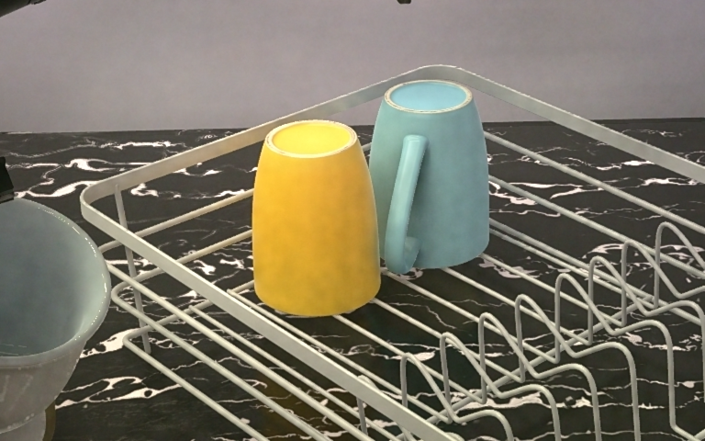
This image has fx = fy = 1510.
| the yellow cup @ (293, 239) width estimate | 7.7 cm. |
| the yellow cup @ (293, 239) overall length | 12.2 cm. |
| the white wire dish rack vs the yellow cup @ (293, 239) nearer | The white wire dish rack. |
| measured distance the yellow cup @ (293, 239) to the white wire dish rack @ (377, 401) | 22.9 cm. |
